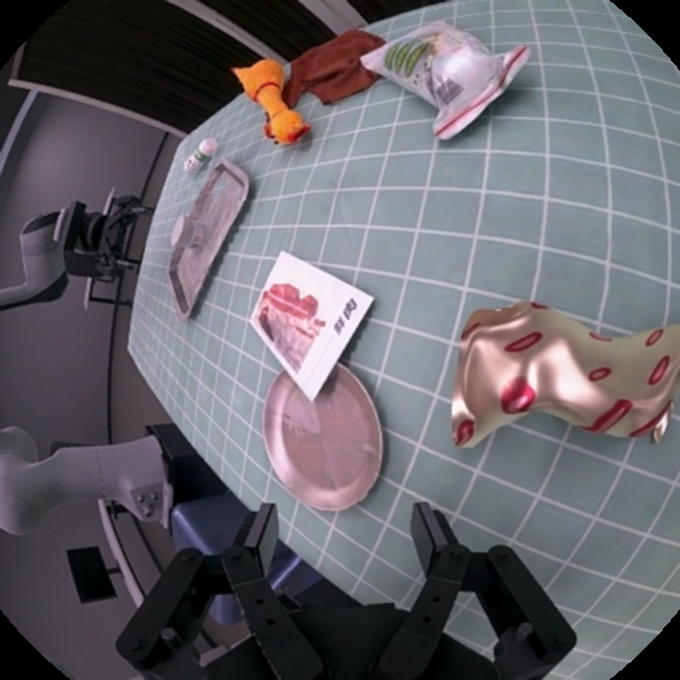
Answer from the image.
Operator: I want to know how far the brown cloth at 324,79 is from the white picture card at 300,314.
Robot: 33.0 centimetres
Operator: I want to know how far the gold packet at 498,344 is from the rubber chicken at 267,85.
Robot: 44.4 centimetres
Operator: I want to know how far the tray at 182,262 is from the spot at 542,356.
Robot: 56.9 centimetres
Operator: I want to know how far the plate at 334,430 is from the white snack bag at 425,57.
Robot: 33.6 centimetres
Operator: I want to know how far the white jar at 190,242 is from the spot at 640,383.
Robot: 52.8 centimetres
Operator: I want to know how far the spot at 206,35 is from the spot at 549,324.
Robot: 115.5 centimetres
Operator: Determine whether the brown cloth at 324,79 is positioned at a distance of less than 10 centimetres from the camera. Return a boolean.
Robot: false
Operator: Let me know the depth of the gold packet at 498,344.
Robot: 11.8 centimetres
